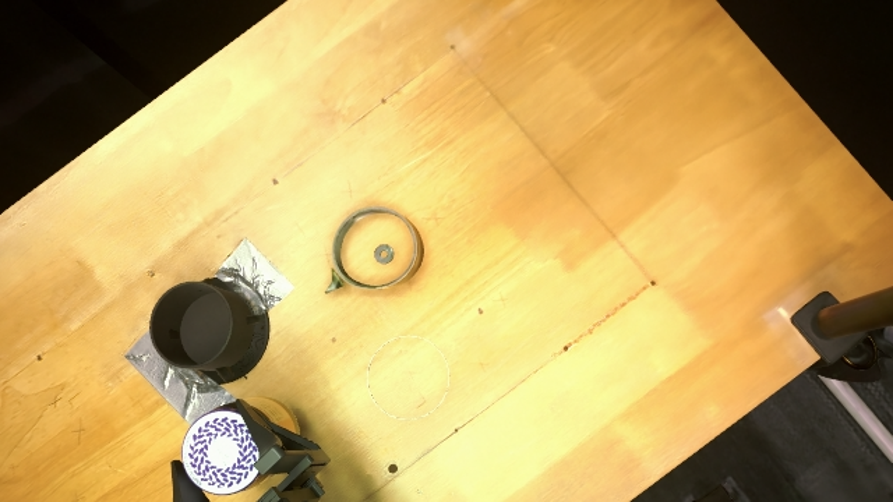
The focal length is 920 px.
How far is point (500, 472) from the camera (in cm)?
84.7
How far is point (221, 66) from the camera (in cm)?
94.1
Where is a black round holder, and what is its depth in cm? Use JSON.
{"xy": [187, 364], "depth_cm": 85.1}
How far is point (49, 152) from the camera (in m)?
1.353
